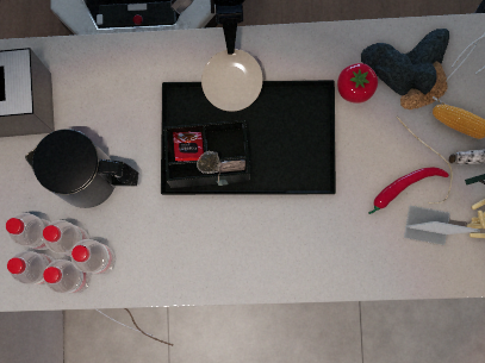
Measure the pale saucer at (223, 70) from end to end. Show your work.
True size ≈ 11.7 cm
Edges: (201, 79), (262, 79)
Size in the image = 262 − 201 = 61 px
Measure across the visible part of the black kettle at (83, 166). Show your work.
True size ≈ 12.3 cm
Edges: (61, 198), (97, 147)
Size in the image = √((97 − 61)² + (198 − 147)²) = 62 px
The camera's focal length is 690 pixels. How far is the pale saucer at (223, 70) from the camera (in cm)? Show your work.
Depth = focal length × true size ÷ size in the image = 690 × 11.7 ÷ 61 = 132.3 cm
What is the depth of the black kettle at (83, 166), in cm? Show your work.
Depth = focal length × true size ÷ size in the image = 690 × 12.3 ÷ 62 = 136.9 cm
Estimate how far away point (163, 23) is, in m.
2.076
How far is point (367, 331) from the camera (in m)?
2.139
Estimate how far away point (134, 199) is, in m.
1.426
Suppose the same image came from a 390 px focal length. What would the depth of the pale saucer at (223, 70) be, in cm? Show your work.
Depth = focal length × true size ÷ size in the image = 390 × 11.7 ÷ 61 = 74.8 cm
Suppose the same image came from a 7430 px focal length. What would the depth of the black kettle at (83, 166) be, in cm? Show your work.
Depth = focal length × true size ÷ size in the image = 7430 × 12.3 ÷ 62 = 1474.0 cm
